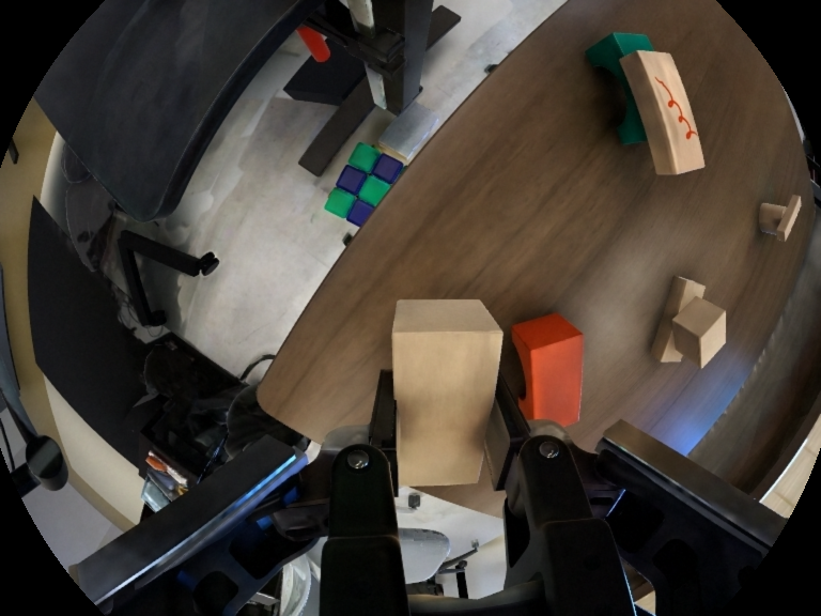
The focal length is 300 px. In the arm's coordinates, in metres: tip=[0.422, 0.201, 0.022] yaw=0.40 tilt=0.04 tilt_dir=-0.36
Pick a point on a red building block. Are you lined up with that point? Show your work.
Red building block: pixel (546, 378)
Where the gripper would land: (426, 326)
Gap right in the image ≈ 0.058 m
Gap up in the image ≈ -0.016 m
Image right, in the arm's axes = (cos(yaw), sin(yaw)) = (cos(0.40), sin(0.40)) = (0.921, 0.389)
Image up, in the arm's axes = (-sin(yaw), cos(yaw)) = (-0.389, 0.921)
Move = gap right × image right + gap up × image up = 0.058 × (0.921, 0.389) + (-0.016) × (-0.389, 0.921) = (0.060, 0.008) m
New position = tip + move = (0.422, 0.201) + (0.060, 0.008) = (0.482, 0.209) m
Length of the move = √(0.060² + 0.008²) = 0.061 m
Lined up (within 0.02 m)? 0.061 ≥ 0.02, so no
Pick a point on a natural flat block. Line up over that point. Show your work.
Natural flat block: pixel (671, 117)
Where the gripper would land: (426, 326)
Gap right in the image ≈ 0.109 m
Gap up in the image ≈ 0.117 m
Image right, in the arm's axes = (cos(yaw), sin(yaw)) = (cos(0.40), sin(0.40)) = (0.921, 0.389)
Image up, in the arm's axes = (-sin(yaw), cos(yaw)) = (-0.389, 0.921)
Move = gap right × image right + gap up × image up = 0.109 × (0.921, 0.389) + 0.117 × (-0.389, 0.921) = (0.055, 0.150) m
New position = tip + move = (0.422, 0.201) + (0.055, 0.150) = (0.477, 0.351) m
Length of the move = √(0.055² + 0.150²) = 0.160 m
Lined up before moving (within 0.02 m)? 0.160 ≥ 0.02, so no
